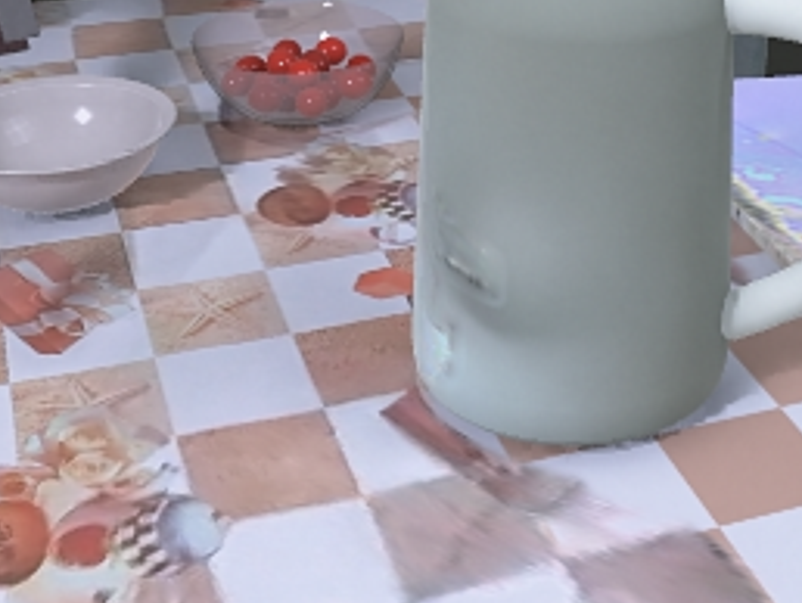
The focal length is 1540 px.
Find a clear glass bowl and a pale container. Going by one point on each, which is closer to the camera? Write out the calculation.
Clear glass bowl: pixel (349, 97), depth ≈ 95.9 cm
Pale container: pixel (561, 163), depth ≈ 62.6 cm
Depths: 62.6 < 95.9
Closer: pale container
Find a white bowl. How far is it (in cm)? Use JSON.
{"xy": [20, 144], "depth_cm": 91.2}
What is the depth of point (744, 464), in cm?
67.7
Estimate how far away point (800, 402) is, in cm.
72.2
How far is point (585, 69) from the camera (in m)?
0.61
